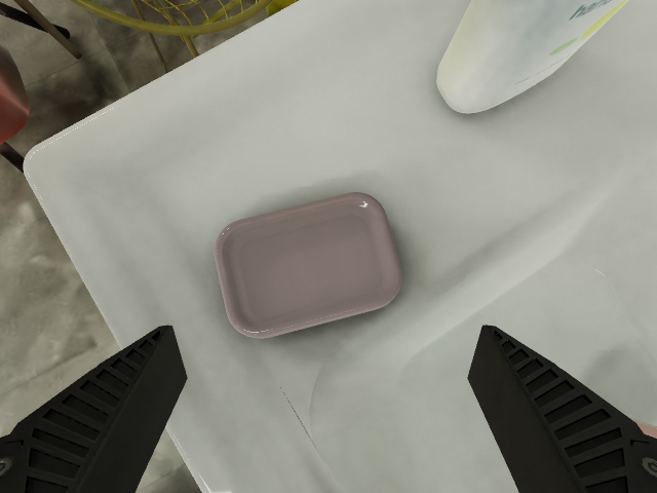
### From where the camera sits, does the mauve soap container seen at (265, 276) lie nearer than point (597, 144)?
yes

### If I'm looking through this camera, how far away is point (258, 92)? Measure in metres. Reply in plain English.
Point (258, 92) sits about 0.231 m away.

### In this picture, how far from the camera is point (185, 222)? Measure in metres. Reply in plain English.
It's about 0.229 m away.

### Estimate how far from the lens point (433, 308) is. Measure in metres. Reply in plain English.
About 0.250 m.

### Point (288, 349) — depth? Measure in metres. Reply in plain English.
Around 0.219 m.

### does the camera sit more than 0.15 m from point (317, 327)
yes

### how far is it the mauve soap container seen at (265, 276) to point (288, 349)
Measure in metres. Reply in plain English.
Close to 0.058 m.

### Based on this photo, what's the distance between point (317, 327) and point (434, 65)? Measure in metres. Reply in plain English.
0.198 m or so.

